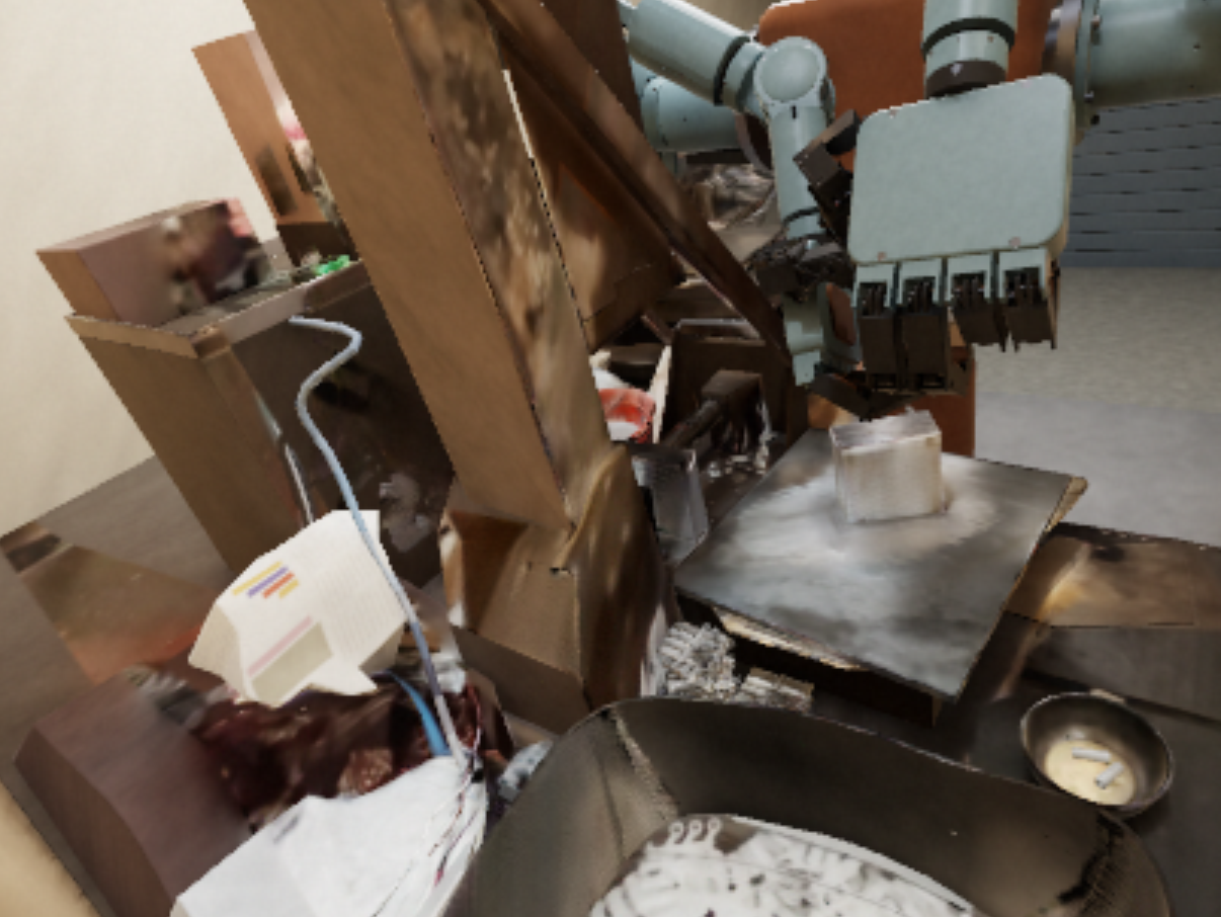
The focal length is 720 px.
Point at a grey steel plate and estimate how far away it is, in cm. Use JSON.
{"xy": [958, 563], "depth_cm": 66.6}
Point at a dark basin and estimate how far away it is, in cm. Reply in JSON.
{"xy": [1015, 860], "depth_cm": 45.0}
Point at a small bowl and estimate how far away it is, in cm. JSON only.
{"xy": [1143, 772], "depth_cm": 56.1}
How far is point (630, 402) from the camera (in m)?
1.03
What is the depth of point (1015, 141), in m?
0.37
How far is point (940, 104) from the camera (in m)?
0.39
